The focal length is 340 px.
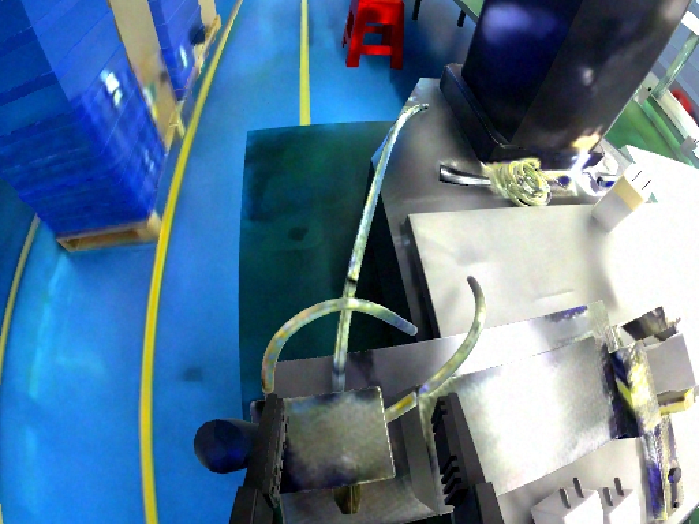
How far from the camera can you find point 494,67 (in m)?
0.282

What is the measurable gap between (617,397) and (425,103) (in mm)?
350

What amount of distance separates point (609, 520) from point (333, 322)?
28.8 centimetres

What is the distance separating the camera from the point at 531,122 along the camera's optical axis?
26.9 centimetres

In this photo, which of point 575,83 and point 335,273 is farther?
point 335,273

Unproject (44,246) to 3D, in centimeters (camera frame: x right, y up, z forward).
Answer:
(-153.5, 7.9, 123.2)

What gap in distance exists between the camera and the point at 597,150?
0.318 metres

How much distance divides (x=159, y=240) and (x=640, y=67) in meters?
1.543

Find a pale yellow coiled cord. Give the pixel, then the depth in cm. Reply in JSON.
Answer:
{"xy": [505, 171], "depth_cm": 30.8}

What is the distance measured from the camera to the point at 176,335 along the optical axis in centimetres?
112.8

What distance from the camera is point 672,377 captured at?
157 millimetres

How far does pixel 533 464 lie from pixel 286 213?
1.080ft

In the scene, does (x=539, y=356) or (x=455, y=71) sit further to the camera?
(x=455, y=71)

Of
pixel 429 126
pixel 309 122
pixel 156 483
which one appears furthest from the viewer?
pixel 309 122

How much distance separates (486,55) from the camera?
11.39 inches

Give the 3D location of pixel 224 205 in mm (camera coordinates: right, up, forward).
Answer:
(-541, 245, 1397)

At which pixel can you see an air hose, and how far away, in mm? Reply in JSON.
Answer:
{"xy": [391, 139], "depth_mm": 261}

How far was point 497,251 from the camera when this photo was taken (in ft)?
0.859

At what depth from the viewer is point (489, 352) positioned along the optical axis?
0.212 metres
